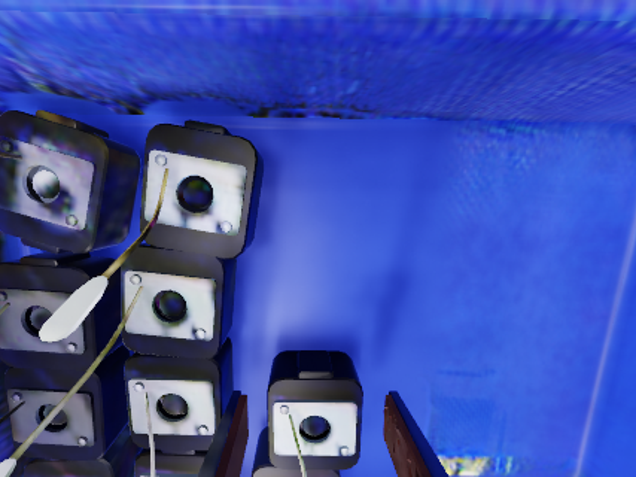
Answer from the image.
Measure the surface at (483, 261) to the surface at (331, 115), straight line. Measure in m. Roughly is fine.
0.11m
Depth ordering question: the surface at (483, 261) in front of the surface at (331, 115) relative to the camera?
no
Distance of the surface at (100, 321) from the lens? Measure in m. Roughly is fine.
0.10m
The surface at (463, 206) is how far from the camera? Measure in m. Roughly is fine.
0.13m
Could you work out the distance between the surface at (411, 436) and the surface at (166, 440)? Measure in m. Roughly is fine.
0.11m
